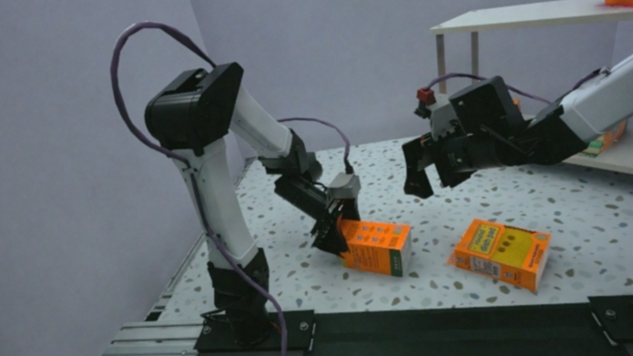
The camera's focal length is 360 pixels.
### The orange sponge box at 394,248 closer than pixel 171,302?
Yes

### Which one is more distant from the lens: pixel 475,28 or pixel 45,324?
pixel 475,28

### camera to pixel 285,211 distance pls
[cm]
96.0

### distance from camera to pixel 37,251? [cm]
56.5

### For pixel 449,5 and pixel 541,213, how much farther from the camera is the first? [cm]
28.8

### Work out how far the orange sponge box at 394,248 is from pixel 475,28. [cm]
52.1

